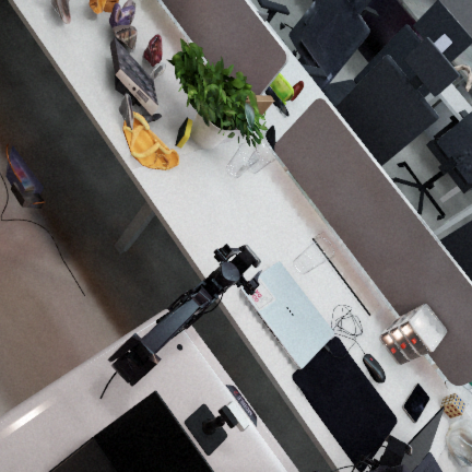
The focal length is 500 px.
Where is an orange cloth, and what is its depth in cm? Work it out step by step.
Pixel: (165, 160)
Opposite edges: (124, 122), (169, 169)
Size in pixels = √((169 - 124)² + (169 - 122)²) = 65 px
Real size ≈ 22.7 cm
Distance = focal length × real size / size in pixels = 500 × 22.7 / 65 = 174.6 cm
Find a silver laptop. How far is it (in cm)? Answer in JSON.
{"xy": [298, 334], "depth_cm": 167.4}
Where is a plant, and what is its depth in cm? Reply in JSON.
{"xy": [220, 115], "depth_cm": 174.8}
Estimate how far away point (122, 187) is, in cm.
260.0
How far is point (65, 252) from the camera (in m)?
2.230
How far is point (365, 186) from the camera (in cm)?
193.3
